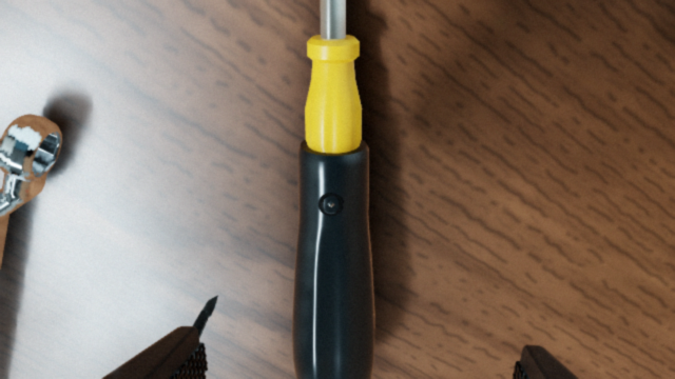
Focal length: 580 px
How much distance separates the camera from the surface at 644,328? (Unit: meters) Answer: The camera is 0.166 meters from the surface at 644,328.
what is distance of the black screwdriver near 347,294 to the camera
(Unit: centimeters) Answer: It's roughly 14.3 centimeters from the lens.
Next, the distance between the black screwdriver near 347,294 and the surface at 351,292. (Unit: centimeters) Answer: Just about 0.1 centimeters.
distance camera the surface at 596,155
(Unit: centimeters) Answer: About 14.4 centimeters from the camera.
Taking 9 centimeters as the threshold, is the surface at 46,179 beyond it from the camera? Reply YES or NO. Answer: YES.
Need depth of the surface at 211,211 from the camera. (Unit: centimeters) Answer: It's about 15.8 centimeters away.
